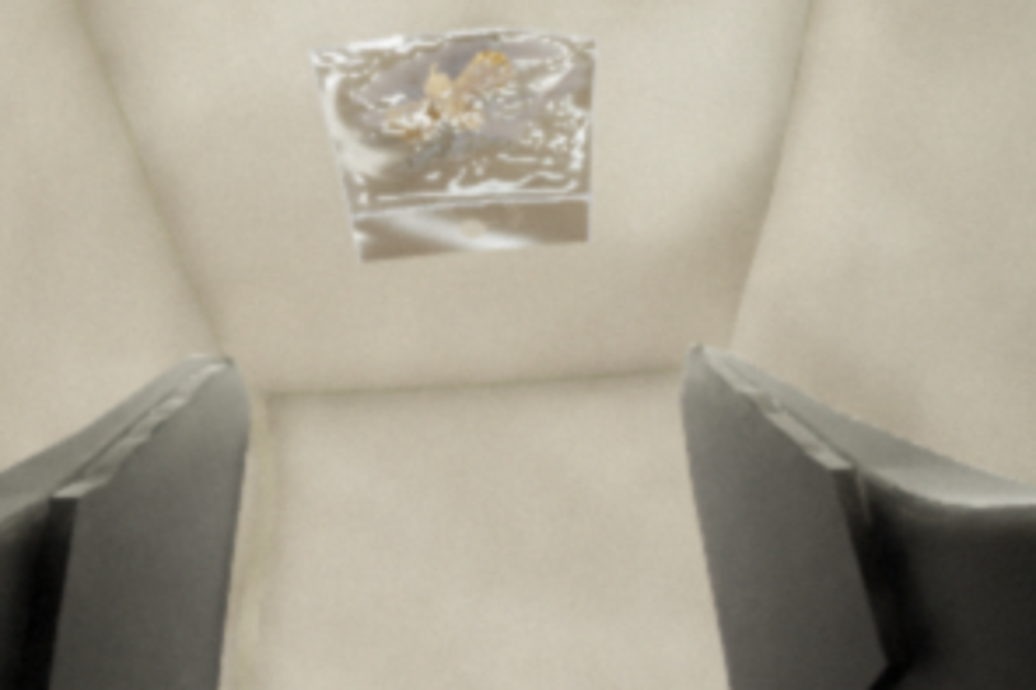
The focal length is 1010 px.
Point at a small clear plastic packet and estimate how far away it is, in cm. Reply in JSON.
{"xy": [428, 117], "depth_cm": 19.7}
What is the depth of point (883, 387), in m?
0.18
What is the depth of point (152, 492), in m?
0.11
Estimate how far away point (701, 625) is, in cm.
25.3
